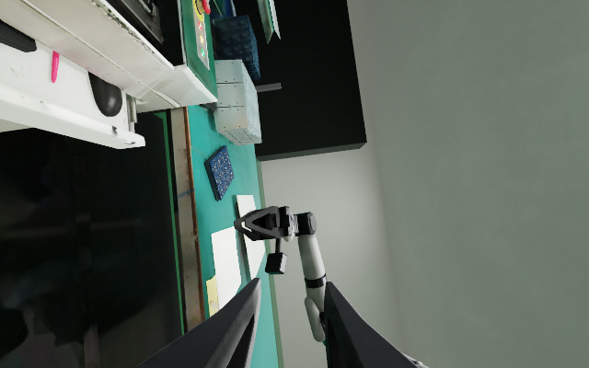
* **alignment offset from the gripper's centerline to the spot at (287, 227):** Left 0.026 m, down 0.160 m.
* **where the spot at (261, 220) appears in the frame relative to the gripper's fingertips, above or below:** Above.
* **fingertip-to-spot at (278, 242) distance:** 0.429 m.
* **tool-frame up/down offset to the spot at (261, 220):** Down 0.169 m.
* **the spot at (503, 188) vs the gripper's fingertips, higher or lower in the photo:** Higher.
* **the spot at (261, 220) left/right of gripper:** Left.
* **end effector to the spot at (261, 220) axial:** 0.400 m.
